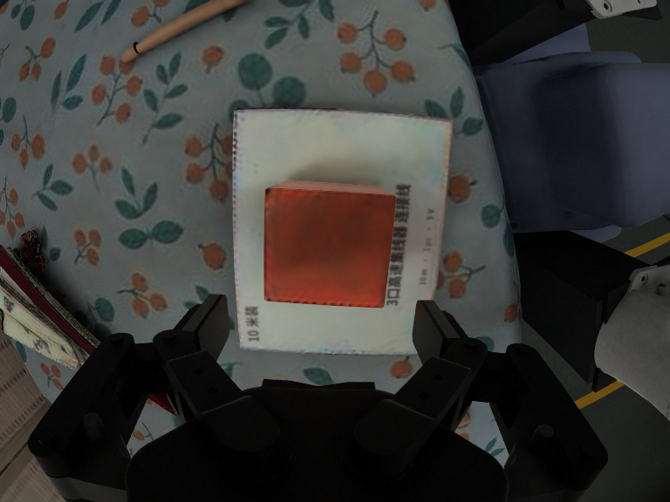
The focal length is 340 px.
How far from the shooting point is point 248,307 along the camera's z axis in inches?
10.74

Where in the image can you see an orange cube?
[319,263]

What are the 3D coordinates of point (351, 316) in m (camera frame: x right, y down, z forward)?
(0.013, 0.055, 0.275)

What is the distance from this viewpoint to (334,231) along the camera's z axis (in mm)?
187

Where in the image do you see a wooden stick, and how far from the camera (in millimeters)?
[160, 33], 235 millimeters

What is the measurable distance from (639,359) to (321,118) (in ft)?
1.412

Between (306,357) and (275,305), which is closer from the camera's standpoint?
(275,305)

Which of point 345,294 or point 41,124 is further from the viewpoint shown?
point 41,124

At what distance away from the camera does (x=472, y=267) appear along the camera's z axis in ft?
1.027

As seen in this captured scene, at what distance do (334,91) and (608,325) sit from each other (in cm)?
42.3

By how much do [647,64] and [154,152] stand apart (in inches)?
23.29

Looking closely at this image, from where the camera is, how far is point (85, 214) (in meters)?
0.298

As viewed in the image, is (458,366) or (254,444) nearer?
(254,444)

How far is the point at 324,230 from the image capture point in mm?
187

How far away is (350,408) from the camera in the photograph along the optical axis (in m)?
0.077

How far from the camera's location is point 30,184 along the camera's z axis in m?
0.286

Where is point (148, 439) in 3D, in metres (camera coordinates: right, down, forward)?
(-0.273, 0.277, 0.387)

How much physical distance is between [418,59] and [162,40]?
0.237 meters

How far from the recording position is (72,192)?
0.290m
